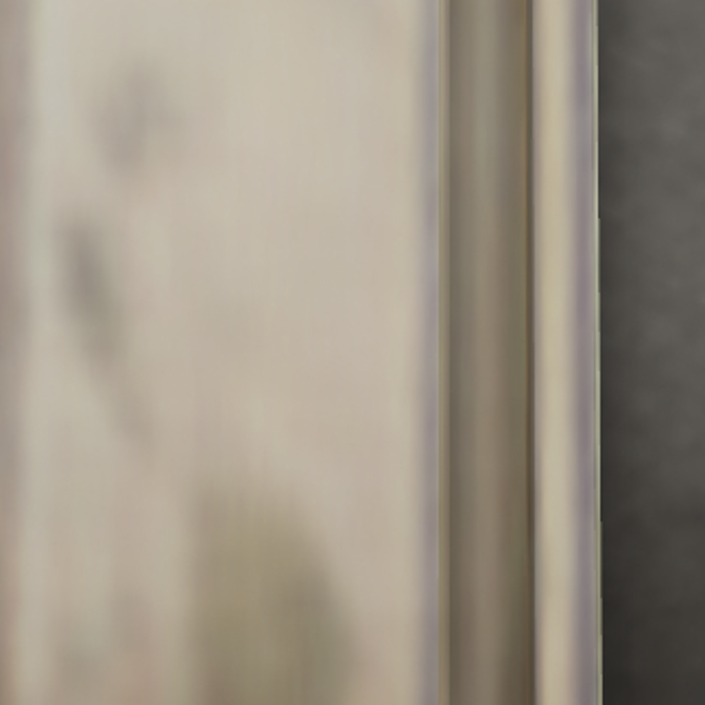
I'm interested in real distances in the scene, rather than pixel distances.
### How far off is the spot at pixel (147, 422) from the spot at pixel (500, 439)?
23 millimetres

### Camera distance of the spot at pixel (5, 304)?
81 millimetres

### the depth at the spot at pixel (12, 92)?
82 millimetres

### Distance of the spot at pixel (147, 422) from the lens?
80 millimetres

